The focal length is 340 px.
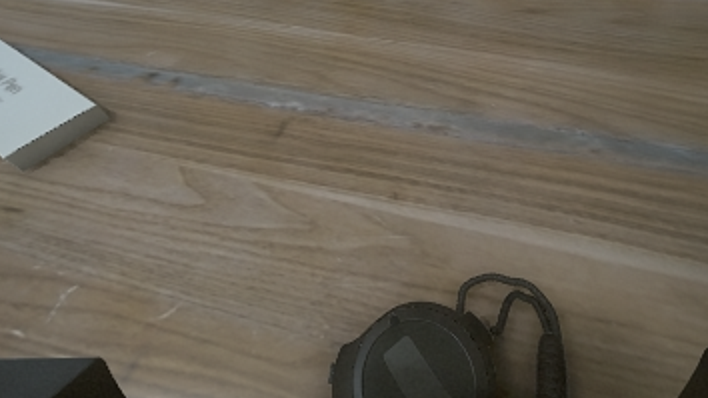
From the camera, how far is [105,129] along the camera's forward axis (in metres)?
0.274

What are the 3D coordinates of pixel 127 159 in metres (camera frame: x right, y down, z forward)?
(-0.153, -0.030, 0.254)

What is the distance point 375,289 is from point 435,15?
0.914 feet

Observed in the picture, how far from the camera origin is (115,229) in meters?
0.223

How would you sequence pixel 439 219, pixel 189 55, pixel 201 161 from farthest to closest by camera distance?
pixel 189 55 > pixel 201 161 > pixel 439 219

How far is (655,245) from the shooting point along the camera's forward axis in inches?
6.73

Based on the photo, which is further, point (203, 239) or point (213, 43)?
point (213, 43)

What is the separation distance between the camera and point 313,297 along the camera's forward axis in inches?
7.22

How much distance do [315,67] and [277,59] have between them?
38mm

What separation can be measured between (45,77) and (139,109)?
0.254 feet

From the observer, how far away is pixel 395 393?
5.45 inches

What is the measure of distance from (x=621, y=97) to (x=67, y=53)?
0.483m

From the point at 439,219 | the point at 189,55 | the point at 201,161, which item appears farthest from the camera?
the point at 189,55

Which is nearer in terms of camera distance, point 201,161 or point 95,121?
point 201,161

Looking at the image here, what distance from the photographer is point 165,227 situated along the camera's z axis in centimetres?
21.9

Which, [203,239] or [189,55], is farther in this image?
[189,55]

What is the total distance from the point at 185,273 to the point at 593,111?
29.1 centimetres

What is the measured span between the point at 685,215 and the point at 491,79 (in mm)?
159

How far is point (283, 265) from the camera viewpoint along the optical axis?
0.195 meters

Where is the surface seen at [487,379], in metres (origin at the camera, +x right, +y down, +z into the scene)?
(0.055, 0.072, 0.137)

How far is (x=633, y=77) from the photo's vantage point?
0.794ft

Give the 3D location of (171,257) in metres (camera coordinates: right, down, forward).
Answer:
(-0.100, 0.031, 0.207)

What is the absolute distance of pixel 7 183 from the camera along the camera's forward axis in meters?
0.254
